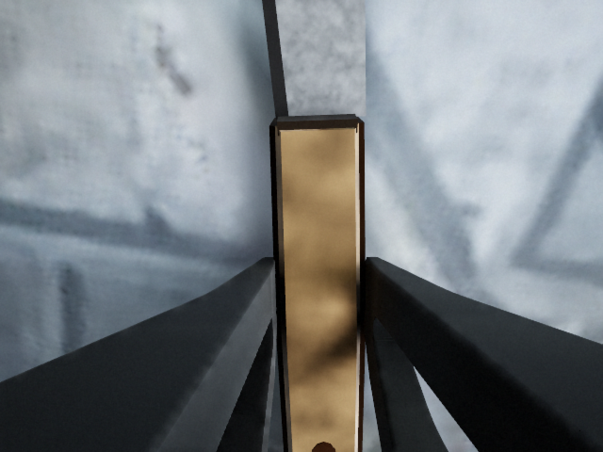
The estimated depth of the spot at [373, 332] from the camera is 85 mm.
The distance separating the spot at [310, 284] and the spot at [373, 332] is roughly 16 mm.
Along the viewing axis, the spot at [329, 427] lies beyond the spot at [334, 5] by 35 mm.
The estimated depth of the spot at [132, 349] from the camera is 40 mm.
